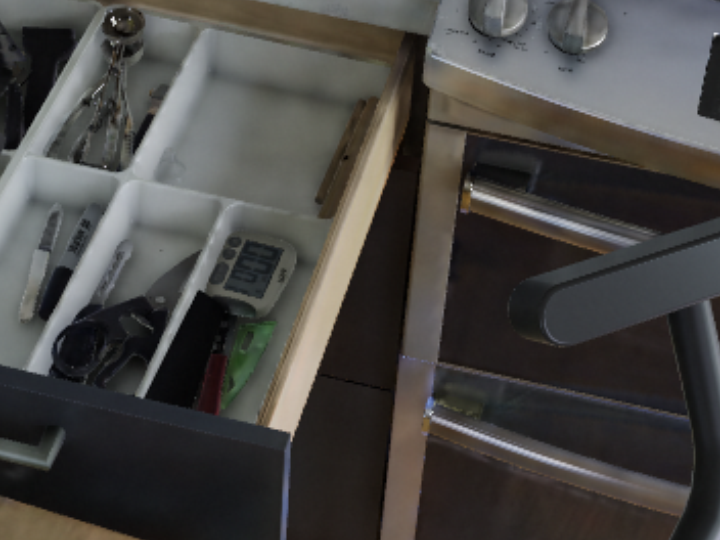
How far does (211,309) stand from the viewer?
1.792 m

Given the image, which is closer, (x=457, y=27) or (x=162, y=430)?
(x=162, y=430)

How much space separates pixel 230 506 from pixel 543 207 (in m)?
0.442

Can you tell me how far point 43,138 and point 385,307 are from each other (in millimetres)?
428

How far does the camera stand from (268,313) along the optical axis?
1.818m

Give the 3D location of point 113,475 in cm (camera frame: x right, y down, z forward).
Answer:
(-18.6, 15.5, 163.3)

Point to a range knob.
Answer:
(502,1)

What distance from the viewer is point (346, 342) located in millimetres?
2221

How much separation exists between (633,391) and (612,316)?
43.18 inches

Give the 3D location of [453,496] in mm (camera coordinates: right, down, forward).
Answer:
(96, 234, 2257)

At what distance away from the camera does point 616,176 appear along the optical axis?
1.912m

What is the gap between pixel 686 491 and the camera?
2.079 meters

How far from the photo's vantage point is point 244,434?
1572 millimetres

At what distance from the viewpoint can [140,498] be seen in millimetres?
1644

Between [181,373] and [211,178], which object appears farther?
[211,178]

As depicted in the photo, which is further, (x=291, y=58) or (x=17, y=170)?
(x=291, y=58)

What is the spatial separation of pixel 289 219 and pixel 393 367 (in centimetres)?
42.3

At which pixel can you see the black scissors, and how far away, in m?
[111, 328], 1.760 m

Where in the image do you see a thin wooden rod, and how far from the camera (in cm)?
(363, 103), 200.8 cm

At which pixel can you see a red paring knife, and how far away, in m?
(219, 358), 1.765 m

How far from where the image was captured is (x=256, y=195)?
1922mm
